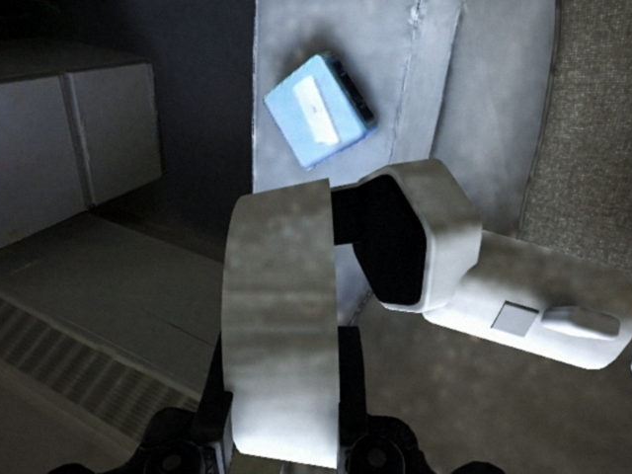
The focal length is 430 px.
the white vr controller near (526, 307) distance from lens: 12.5 centimeters
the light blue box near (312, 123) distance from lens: 58.3 centimeters
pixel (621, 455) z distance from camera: 49.3 centimeters
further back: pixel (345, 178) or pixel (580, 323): pixel (345, 178)
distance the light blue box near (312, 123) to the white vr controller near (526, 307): 49.5 centimeters
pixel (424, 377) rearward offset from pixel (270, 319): 47.6 centimeters
